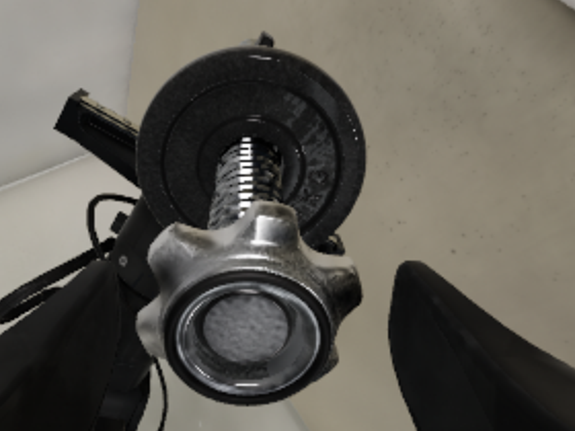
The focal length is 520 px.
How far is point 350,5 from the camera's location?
41.1cm

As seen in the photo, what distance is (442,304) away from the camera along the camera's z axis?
0.335 ft

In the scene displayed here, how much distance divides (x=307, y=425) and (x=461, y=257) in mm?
529

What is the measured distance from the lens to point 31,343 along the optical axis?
8.4cm

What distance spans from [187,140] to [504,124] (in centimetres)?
24.5

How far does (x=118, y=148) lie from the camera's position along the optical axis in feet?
0.839

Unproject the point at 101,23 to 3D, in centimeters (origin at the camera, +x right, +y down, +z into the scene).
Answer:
(-24.9, -25.7, 66.9)

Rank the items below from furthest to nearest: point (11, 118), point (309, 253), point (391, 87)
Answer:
point (11, 118), point (391, 87), point (309, 253)

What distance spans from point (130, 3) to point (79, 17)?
0.237 ft

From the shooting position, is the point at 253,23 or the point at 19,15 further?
the point at 19,15

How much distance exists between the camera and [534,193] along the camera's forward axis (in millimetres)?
368

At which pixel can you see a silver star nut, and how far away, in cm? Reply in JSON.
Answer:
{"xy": [282, 265], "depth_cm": 11.3}

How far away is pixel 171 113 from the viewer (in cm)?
19.3

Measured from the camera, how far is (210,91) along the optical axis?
0.630 feet

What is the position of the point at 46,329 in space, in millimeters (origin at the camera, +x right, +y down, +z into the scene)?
(-42, 19, 89)

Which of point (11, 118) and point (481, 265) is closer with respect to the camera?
point (481, 265)

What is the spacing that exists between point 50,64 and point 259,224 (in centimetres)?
67.6

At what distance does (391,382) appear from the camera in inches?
24.22
